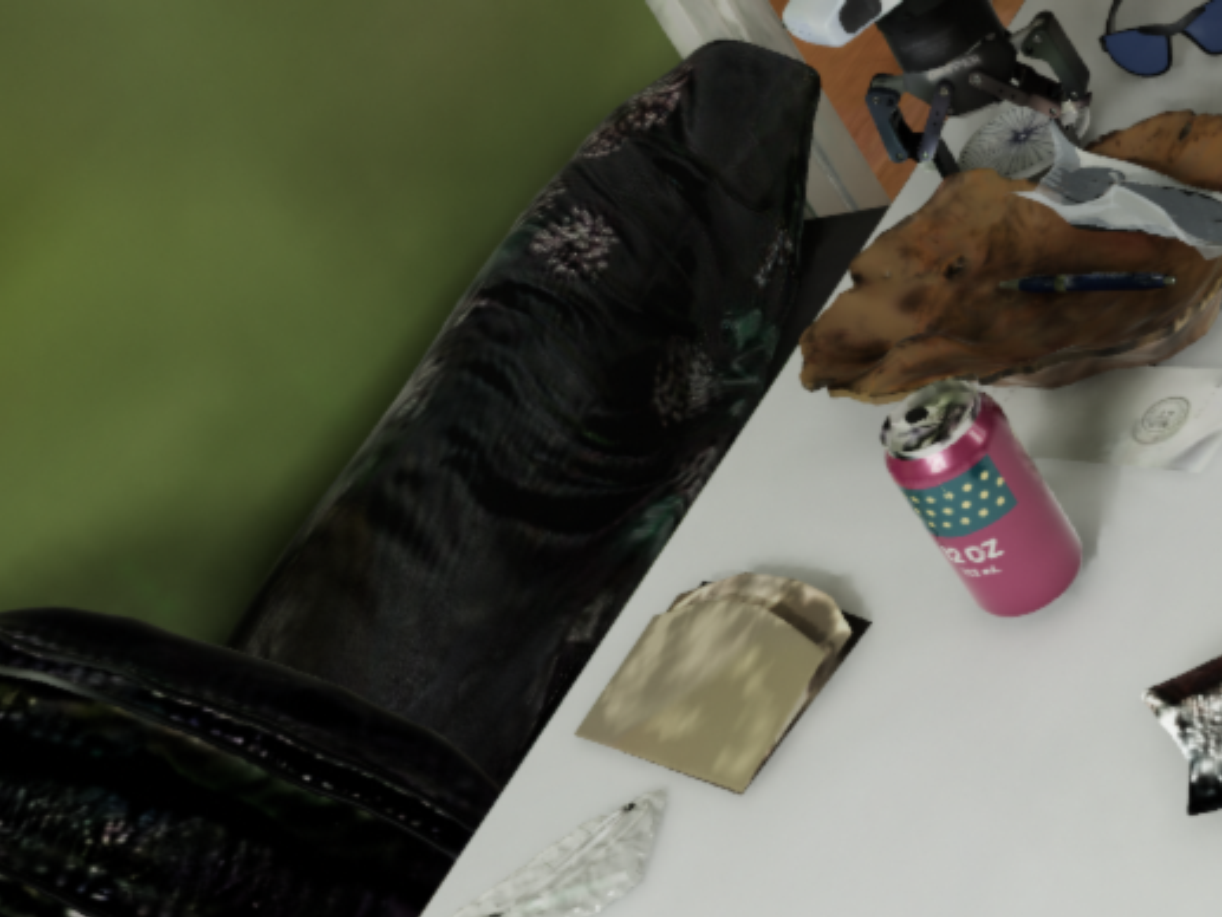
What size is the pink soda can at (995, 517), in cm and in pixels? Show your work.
Actual span ≈ 13.1 cm
Edges: (912, 392), (1052, 602)
Span in pixels = √((1052 − 912)² + (602 − 392)²) = 252 px
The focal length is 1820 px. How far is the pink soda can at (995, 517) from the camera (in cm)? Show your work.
Distance = focal length × actual span / span in pixels = 1820 × 13.1 / 252 = 94.6 cm
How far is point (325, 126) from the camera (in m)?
1.661
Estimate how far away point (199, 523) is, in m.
1.573
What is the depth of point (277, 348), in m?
1.628
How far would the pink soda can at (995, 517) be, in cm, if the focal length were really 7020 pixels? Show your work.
Distance = focal length × actual span / span in pixels = 7020 × 13.1 / 252 = 364.9 cm
